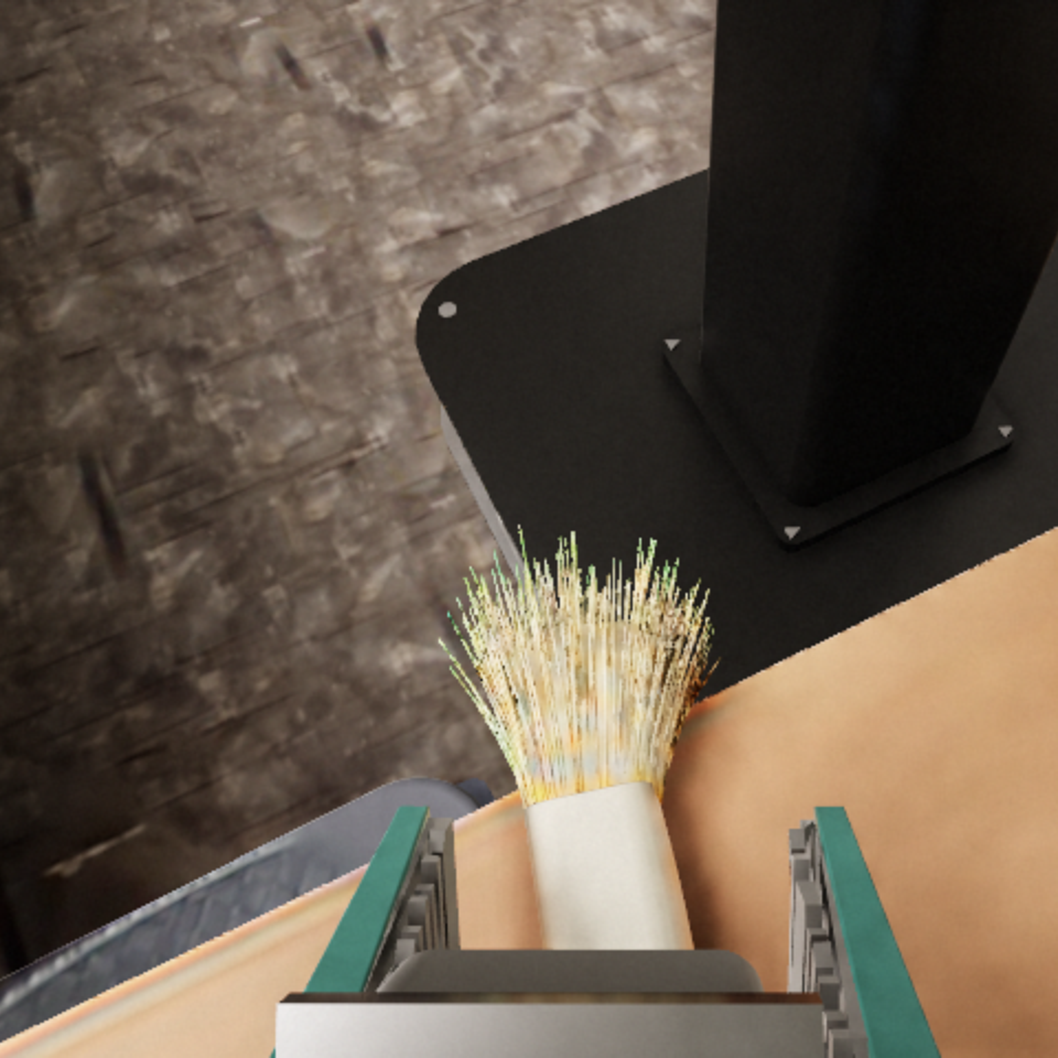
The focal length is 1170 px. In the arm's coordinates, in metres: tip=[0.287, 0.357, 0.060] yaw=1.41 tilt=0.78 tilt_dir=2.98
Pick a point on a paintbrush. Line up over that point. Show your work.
Paintbrush: pixel (611, 675)
Going straight down, the gripper lands at: (624, 897)
Offset right in the picture: about -0.002 m
Offset up in the picture: about 0.033 m
Picture right, in the arm's axes = (cos(yaw), sin(yaw)) = (cos(1.41), sin(1.41)) = (0.160, 0.987)
Picture up, in the arm's axes = (-sin(yaw), cos(yaw)) = (-0.987, 0.160)
Move = offset right * picture right + offset up * picture up = -0.002 * (0.160, 0.987) + 0.033 * (-0.987, 0.160) = (-0.033, 0.003) m
Goal = tip + move = (0.287, 0.357) + (-0.033, 0.003) = (0.254, 0.360) m
Length of the move = sqrt((-0.033)^2 + 0.003^2) = 0.033 m
Lined up before moving (within 0.02 m)? 0.033 >= 0.02, so no
